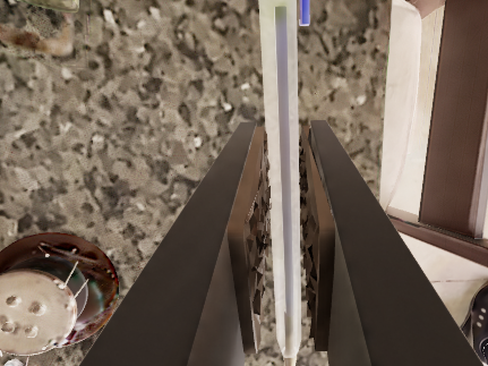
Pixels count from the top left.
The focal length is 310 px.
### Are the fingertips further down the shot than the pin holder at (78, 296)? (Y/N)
N

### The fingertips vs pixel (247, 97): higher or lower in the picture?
lower

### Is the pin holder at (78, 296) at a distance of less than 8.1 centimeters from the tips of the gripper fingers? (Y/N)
N

